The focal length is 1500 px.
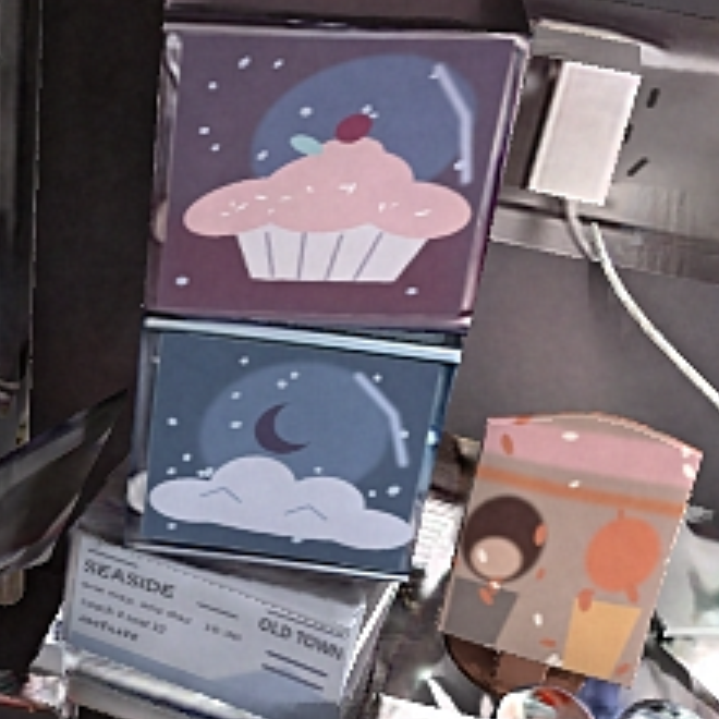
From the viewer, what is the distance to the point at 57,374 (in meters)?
0.622

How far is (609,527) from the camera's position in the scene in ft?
1.560

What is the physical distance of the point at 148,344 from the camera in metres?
0.404

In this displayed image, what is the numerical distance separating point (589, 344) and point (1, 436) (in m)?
0.241

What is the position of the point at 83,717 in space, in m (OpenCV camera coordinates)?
(-0.117, 0.150, 0.648)

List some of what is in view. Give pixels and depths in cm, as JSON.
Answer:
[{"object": "blue storage cube", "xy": [272, 423], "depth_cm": 42.1}, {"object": "pale blue-grey box", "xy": [285, 665], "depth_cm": 46.2}, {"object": "orange-tan cartoon panel", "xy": [514, 606], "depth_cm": 48.1}]

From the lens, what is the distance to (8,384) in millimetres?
597

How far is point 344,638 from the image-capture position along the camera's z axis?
44.7 cm

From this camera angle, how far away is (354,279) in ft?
1.287

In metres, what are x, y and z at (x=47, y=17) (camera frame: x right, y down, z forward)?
(-0.111, -0.121, 0.515)

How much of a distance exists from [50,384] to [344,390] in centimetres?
24.7

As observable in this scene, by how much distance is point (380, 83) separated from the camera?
0.357m

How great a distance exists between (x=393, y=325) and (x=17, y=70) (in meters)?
0.185

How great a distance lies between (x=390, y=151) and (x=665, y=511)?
0.548 ft

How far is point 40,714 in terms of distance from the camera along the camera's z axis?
466mm
